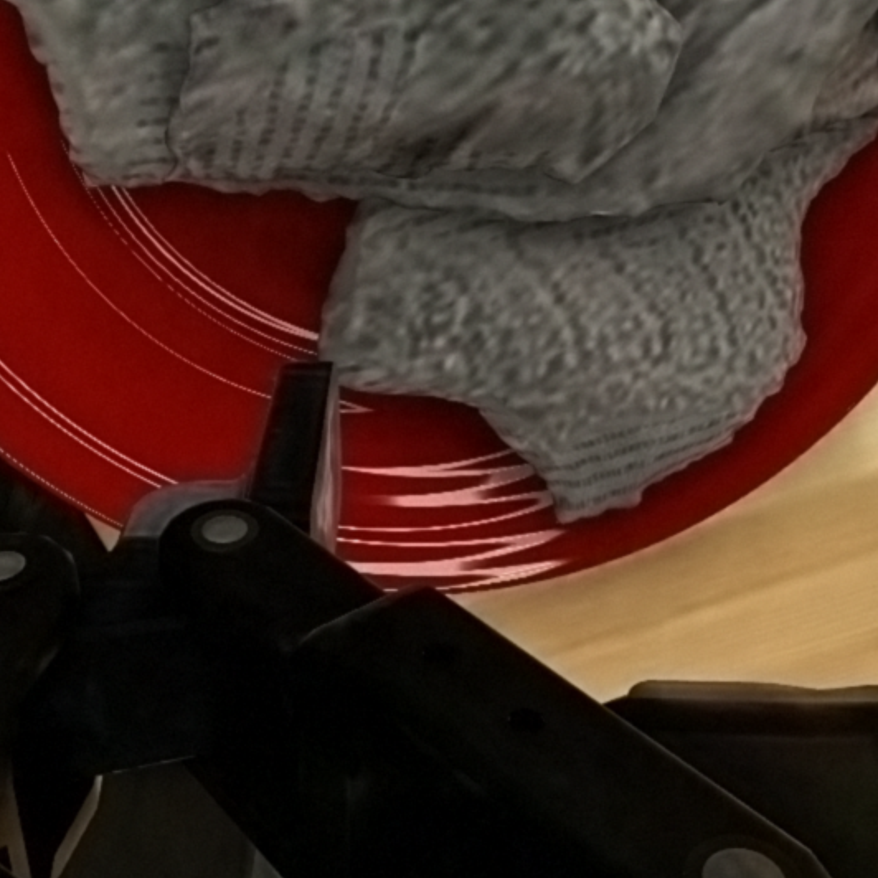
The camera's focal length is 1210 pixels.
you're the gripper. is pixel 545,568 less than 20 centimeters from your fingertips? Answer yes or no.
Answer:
Yes
